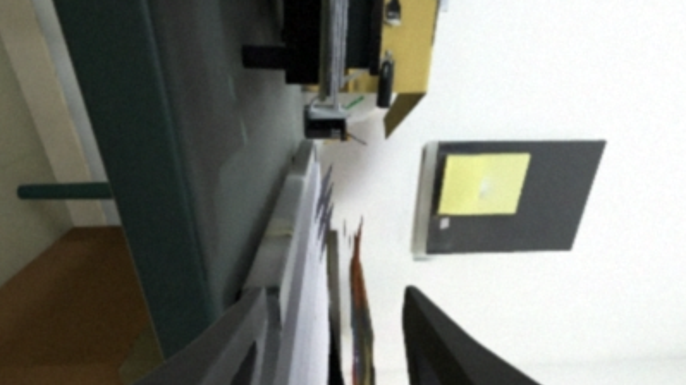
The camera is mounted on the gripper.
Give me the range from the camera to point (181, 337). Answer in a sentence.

Point (181, 337) appears at a camera distance of 19.8cm.

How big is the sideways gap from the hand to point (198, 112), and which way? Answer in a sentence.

To line the gripper up with point (198, 112), it needs to move 6.8cm left.

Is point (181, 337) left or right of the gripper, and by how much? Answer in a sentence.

With respect to the gripper tips, the lateral displacement of point (181, 337) is 8.9cm left.

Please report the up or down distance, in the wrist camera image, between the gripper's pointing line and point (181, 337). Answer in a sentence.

In the tool frame, the up-or-down offset from the tool line to point (181, 337) is 8.5cm down.

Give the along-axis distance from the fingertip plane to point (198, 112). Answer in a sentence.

Only counting the approach direction, point (198, 112) is forward of the fingertip plane by 9.8cm.

